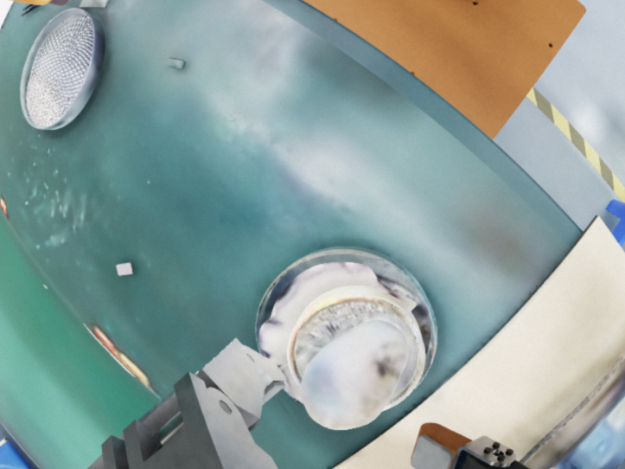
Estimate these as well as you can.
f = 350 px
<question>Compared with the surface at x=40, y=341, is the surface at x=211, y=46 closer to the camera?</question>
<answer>yes</answer>
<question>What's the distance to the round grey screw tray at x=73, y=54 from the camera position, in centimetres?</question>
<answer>23.6</answer>
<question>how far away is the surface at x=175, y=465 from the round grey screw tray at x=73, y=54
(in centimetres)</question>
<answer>33.1</answer>
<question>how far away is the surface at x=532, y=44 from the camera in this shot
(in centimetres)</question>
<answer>52.5</answer>
